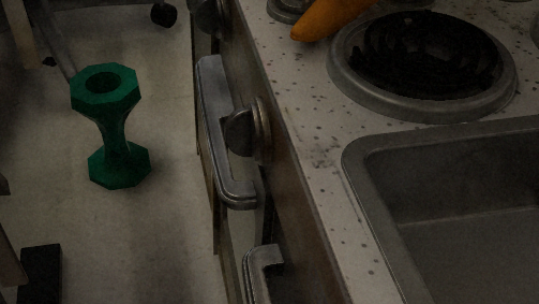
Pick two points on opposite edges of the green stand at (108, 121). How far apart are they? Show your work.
Physical size ≈ 24.6 cm
Opposite edges: (100, 63), (118, 188)
Size in pixels = sqrt((118 - 100)^2 + (188 - 63)^2) = 126 px
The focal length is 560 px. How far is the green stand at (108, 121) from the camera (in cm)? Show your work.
Distance from the camera = focal length * physical size / size in pixels = 560 * 24.6 / 126 = 109.3 cm
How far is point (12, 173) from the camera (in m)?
1.192
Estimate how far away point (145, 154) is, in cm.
119.1
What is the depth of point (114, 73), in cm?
105.3
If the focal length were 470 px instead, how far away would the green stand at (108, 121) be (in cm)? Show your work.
Distance from the camera = focal length * physical size / size in pixels = 470 * 24.6 / 126 = 91.8 cm
